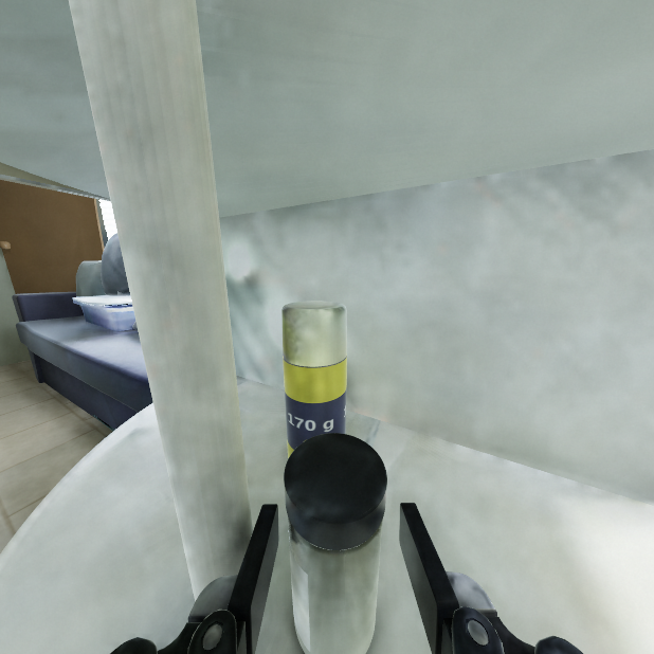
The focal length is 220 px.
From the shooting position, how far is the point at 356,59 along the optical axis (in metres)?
0.080

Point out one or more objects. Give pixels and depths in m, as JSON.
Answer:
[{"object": "bottle", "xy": [328, 610], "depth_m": 0.092}]

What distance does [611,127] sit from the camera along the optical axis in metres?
0.115

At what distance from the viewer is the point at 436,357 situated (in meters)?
0.226

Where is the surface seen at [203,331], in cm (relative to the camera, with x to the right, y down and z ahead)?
(-3.9, 0.2, 7.2)

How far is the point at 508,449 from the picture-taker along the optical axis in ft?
0.692

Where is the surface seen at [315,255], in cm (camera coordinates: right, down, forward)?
(-1.3, -8.5, 26.9)

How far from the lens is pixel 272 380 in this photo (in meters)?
0.350

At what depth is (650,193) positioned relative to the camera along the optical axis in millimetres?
140

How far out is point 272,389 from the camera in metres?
0.343

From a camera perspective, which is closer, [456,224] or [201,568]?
[201,568]

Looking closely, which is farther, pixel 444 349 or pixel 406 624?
pixel 444 349

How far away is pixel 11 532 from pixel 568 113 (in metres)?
1.438

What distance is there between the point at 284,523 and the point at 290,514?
0.102m

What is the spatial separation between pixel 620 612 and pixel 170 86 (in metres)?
0.298

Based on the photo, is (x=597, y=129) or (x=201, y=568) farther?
(x=597, y=129)

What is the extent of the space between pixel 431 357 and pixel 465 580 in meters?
0.172

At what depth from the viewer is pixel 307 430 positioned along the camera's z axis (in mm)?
179
